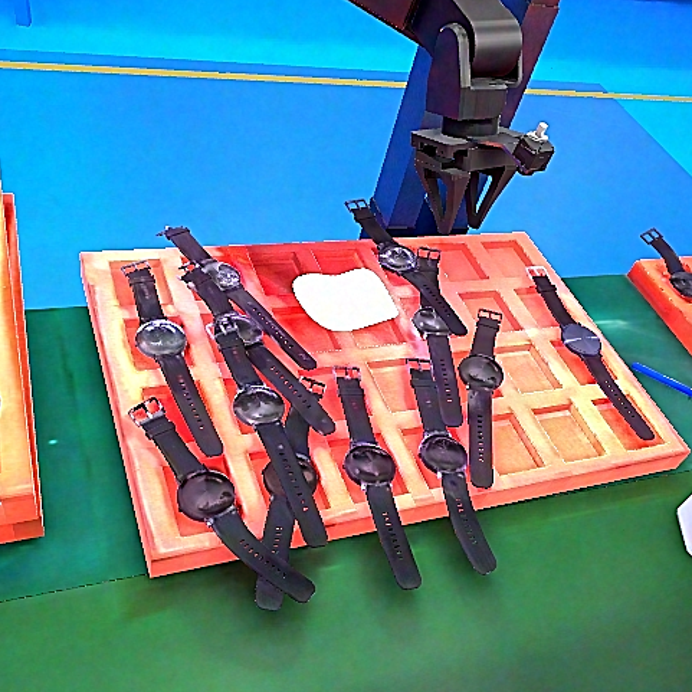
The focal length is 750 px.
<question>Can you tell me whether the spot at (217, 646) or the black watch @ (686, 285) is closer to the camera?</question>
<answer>the spot at (217, 646)</answer>
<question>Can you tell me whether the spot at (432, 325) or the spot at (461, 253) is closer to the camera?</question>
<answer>the spot at (432, 325)</answer>
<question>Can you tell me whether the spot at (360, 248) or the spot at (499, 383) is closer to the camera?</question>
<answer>the spot at (499, 383)</answer>
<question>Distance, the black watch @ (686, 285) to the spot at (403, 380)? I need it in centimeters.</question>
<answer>roughly 42.9 cm</answer>
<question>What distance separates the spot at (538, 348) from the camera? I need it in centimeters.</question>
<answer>roughly 78.8 cm</answer>
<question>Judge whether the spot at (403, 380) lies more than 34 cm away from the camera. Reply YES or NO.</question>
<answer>YES</answer>
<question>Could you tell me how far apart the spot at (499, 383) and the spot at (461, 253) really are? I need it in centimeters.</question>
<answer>roughly 22.2 cm</answer>
